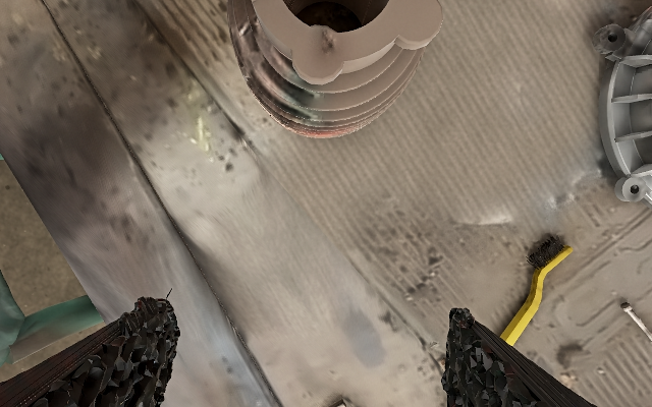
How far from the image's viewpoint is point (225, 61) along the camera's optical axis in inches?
12.16

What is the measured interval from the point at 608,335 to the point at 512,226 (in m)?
0.124

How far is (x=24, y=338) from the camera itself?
0.538m

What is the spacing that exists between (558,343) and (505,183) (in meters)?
0.140

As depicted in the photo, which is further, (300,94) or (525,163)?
(525,163)

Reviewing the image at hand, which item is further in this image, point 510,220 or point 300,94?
point 510,220

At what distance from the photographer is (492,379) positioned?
0.238 feet

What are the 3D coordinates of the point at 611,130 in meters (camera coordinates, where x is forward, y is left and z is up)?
(0.310, -0.217, 0.055)

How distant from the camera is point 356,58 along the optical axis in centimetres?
20.3

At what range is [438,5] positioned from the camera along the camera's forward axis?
0.203 metres

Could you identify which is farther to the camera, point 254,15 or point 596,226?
point 596,226

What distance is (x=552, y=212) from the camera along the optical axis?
12.89 inches

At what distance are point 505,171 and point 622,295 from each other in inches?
5.65

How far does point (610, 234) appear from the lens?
1.085ft

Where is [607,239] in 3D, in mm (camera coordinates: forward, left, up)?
(331, -228, -29)

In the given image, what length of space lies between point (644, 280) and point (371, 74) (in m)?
0.291

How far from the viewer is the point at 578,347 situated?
1.106 ft
